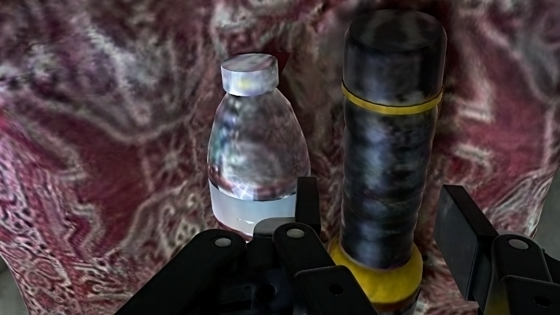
[request] Depth estimate for the point at x=375, y=244, please.
(A) 16 cm
(B) 50 cm
(C) 9 cm
(D) 28 cm
[reply] (D) 28 cm
[request] Which lies at the greater depth: the point at x=136, y=41 or the point at x=313, y=108?
(A) the point at x=136, y=41
(B) the point at x=313, y=108
[reply] (B) the point at x=313, y=108
[request] Which one is less deep in the scene, the point at x=444, y=236 or the point at x=79, y=175?
(A) the point at x=444, y=236
(B) the point at x=79, y=175
[reply] (A) the point at x=444, y=236
